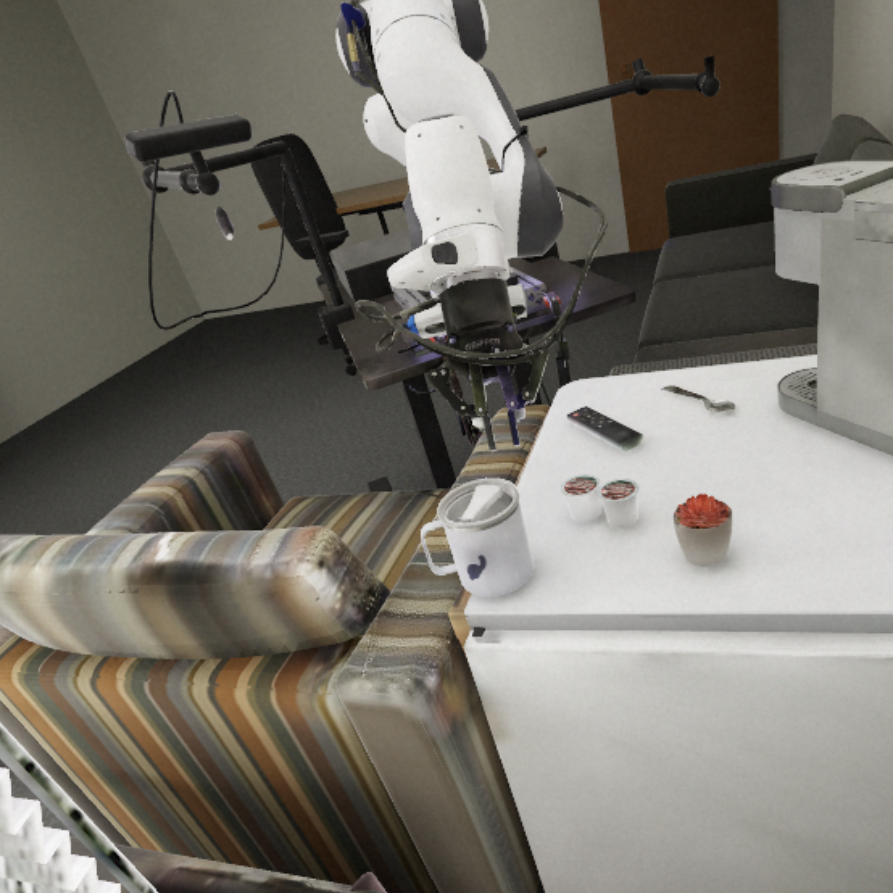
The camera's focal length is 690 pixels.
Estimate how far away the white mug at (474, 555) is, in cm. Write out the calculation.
Actual size ≈ 11.9 cm
Edges: (429, 565), (530, 545)
Size in the image = sqrt((530 - 429)^2 + (565 - 545)^2) = 103 px
Distance = focal length * actual size / size in the image = 690 * 11.9 / 103 = 79.7 cm
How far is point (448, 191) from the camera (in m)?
0.706
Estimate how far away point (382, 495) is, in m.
1.570
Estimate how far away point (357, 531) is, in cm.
144.8
